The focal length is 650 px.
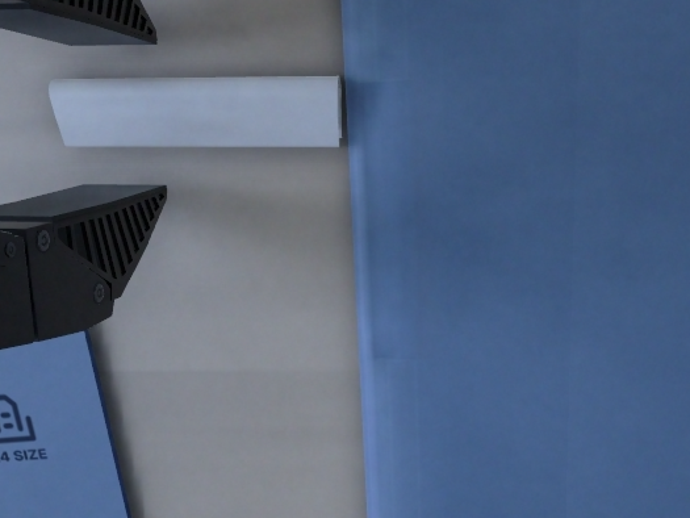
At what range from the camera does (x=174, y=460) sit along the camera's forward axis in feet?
0.79

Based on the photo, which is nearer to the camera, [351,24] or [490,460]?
[351,24]

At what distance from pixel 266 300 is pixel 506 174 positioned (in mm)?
90

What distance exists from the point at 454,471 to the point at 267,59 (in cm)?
15.0

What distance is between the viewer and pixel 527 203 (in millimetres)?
201

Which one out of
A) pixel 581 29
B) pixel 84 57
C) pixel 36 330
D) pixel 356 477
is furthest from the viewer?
pixel 356 477

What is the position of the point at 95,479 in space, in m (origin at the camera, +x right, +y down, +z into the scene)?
(-0.092, 0.081, 0.241)

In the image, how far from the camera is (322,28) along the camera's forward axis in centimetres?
20.0

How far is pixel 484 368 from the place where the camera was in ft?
0.70

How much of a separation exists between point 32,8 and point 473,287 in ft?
0.47

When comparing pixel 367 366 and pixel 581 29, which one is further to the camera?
pixel 367 366

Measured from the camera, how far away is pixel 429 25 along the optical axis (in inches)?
7.49

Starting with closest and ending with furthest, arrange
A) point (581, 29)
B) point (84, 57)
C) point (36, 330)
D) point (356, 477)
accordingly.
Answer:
point (36, 330), point (581, 29), point (84, 57), point (356, 477)

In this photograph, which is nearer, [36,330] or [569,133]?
[36,330]

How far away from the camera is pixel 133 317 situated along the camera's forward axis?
229mm

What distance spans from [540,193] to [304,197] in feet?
0.25

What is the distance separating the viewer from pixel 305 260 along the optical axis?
218mm

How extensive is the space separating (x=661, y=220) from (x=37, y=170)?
20.4cm

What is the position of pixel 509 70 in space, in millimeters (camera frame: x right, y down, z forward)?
(49, -56, 192)

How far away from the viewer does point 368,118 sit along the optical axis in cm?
20.0

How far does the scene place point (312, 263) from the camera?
218mm

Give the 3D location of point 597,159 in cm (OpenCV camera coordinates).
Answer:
(7.7, -3.0, 19.7)

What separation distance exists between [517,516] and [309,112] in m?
0.15
